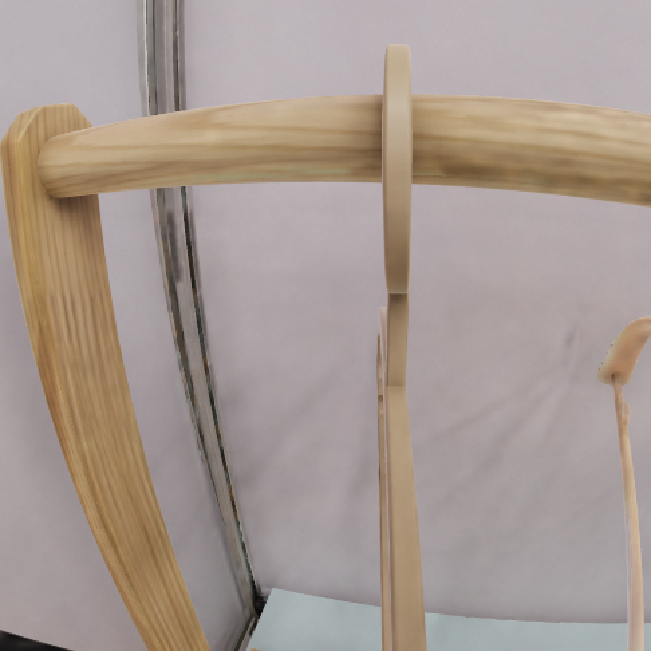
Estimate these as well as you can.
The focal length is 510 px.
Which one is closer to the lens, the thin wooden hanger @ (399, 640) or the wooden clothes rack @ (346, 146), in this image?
The nearer one is the thin wooden hanger.
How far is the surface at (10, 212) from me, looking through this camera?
19 centimetres.
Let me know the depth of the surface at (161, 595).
It's about 29 centimetres away.
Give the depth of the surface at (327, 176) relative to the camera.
It's about 16 centimetres away.
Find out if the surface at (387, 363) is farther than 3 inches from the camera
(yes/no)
Yes
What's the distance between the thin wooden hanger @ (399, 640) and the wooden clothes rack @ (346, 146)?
About 13 centimetres apart.
